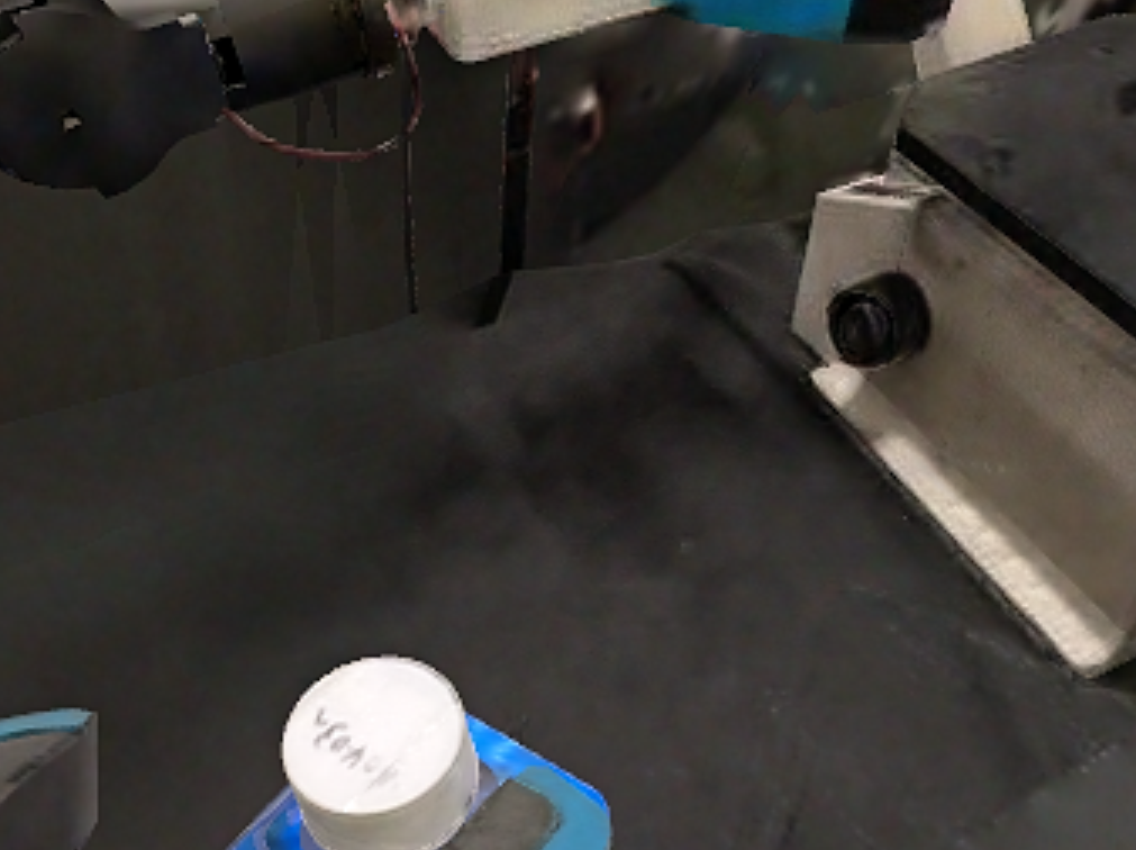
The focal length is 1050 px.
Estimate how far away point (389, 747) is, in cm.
22.3
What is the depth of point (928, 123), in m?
0.416
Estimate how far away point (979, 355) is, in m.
0.475
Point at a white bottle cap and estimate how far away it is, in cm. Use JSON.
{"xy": [389, 733], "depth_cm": 22.5}
